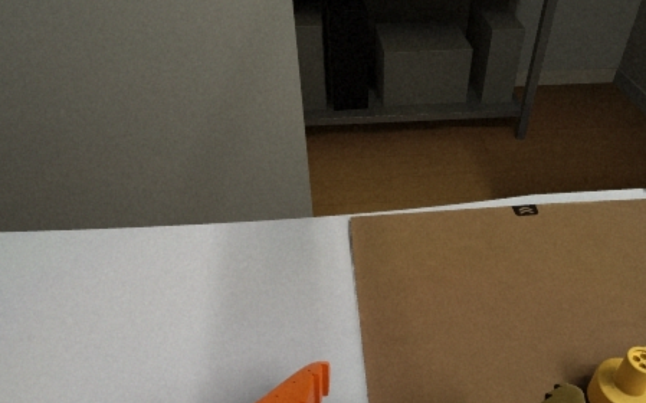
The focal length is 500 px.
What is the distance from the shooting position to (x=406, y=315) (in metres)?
0.237

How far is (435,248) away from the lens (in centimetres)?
27.1

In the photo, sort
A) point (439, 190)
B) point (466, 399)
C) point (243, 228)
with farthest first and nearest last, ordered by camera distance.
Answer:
point (439, 190)
point (243, 228)
point (466, 399)

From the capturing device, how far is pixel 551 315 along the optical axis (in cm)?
23.1

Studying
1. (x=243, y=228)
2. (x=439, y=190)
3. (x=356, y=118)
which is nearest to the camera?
(x=243, y=228)

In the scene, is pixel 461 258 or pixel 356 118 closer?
pixel 461 258

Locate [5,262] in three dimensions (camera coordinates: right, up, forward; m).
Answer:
(-0.172, -0.034, 0.288)

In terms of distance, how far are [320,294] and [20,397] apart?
136 millimetres

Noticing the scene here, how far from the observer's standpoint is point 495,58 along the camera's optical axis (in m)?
1.629

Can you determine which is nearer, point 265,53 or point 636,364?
point 636,364

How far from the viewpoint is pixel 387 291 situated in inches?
9.84

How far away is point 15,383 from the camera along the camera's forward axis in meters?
0.226

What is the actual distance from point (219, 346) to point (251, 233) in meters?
0.078

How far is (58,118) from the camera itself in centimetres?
73.1

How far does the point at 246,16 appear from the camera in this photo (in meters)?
0.673

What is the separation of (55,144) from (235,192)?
257 mm

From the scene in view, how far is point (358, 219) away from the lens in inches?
11.53

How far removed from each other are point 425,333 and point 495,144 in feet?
5.312

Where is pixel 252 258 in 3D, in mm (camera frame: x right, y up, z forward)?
(-38, -32, 279)

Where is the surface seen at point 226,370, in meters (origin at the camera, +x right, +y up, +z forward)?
(-0.042, -0.075, 0.223)

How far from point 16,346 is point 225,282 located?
3.80 inches

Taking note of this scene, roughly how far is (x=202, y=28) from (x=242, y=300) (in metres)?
0.513
